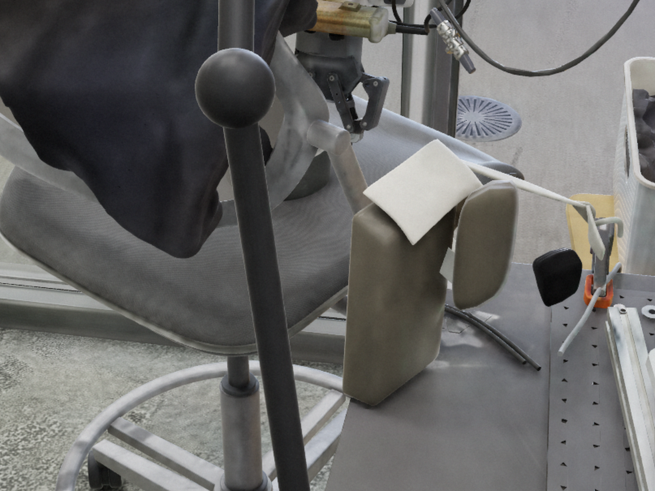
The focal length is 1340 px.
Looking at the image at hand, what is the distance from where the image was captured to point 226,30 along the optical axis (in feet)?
2.18

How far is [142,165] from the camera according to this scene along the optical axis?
1088 mm

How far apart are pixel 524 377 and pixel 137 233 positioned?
0.35 metres

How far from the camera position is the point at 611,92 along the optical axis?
10.778ft

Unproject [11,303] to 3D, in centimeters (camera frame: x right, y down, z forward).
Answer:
(-58.5, 10.7, 250.3)

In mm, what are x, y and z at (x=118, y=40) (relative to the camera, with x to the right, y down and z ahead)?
(-163, -159, 1047)

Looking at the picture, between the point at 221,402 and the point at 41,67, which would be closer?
the point at 41,67

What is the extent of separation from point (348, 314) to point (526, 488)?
19.5 cm

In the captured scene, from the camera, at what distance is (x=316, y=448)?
2073mm

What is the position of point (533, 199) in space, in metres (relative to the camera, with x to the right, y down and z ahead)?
(0.447, -0.100, 2.898)

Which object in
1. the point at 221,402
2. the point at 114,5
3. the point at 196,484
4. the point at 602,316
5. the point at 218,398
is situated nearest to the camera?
the point at 114,5

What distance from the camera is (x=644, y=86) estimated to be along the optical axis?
1.62 meters

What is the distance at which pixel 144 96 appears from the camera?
3.446ft

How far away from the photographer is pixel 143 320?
1.39 metres

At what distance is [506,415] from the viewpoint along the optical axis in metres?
1.11

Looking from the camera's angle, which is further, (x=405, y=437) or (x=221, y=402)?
(x=221, y=402)

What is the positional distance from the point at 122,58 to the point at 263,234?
1.311 feet

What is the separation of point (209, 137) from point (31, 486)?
1.30 metres

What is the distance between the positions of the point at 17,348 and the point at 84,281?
111.6cm

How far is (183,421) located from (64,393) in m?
0.23

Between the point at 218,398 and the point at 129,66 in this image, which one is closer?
the point at 129,66

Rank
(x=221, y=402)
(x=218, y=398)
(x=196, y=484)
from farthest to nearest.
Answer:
1. (x=218, y=398)
2. (x=196, y=484)
3. (x=221, y=402)

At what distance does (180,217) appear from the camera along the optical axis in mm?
1083
